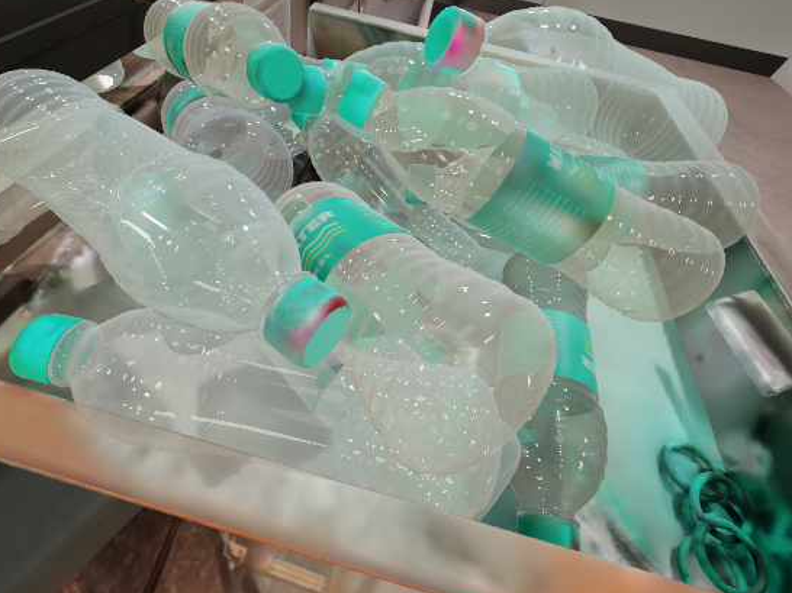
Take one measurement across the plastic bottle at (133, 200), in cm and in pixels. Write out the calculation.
Actual size ≈ 5.8 cm
Edge pixels: (95, 250), (178, 145)
Size in the image = √((178 - 95)² + (250 - 145)²) = 134 px
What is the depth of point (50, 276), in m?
0.299
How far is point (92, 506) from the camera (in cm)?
74.5
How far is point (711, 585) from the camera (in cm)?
22.1
